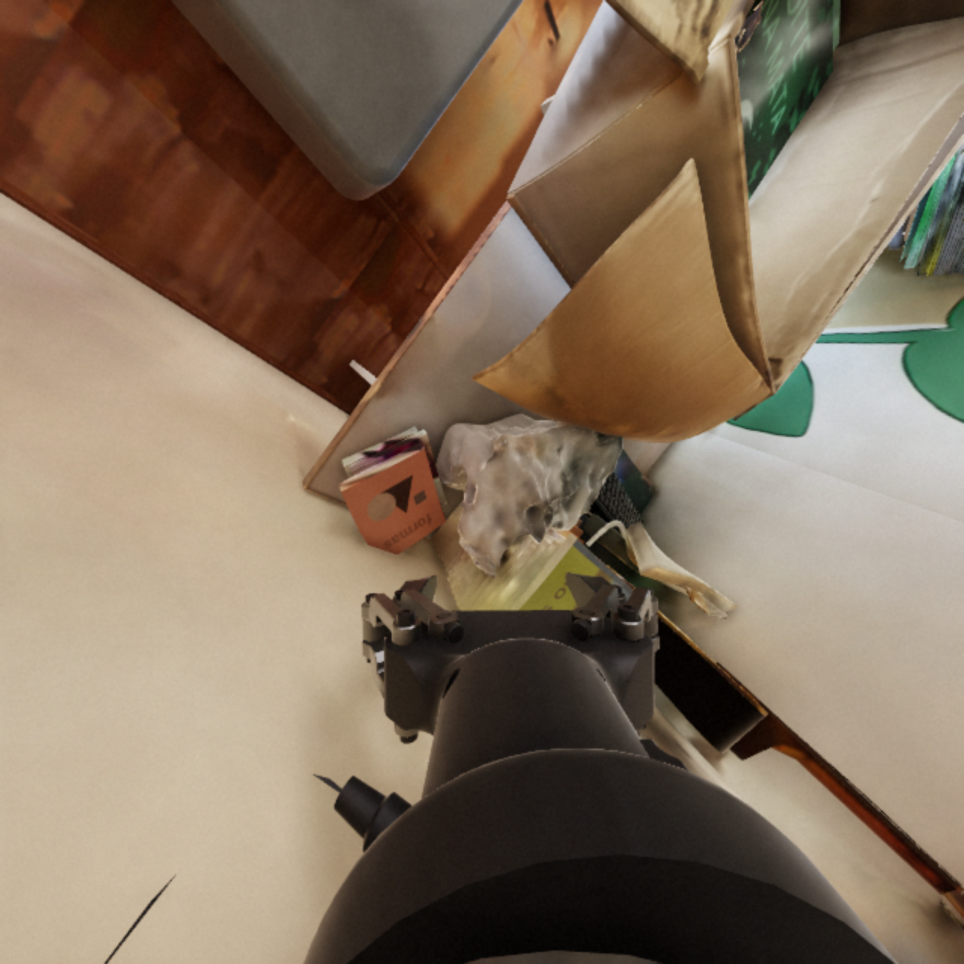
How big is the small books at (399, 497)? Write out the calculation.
True size ≈ 11.7 cm
Endpoints: (375, 444), (418, 540)
Apparent size = sqrt((418 - 375)^2 + (540 - 444)^2) = 105 px
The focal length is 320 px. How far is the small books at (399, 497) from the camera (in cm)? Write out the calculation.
Distance from the camera = focal length * true size / apparent size = 320 * 11.7 / 105 = 35.7 cm
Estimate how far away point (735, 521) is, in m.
0.581
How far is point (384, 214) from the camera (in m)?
0.833
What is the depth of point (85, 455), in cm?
19.3
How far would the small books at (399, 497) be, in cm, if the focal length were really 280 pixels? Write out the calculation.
Distance from the camera = focal length * true size / apparent size = 280 * 11.7 / 105 = 31.2 cm
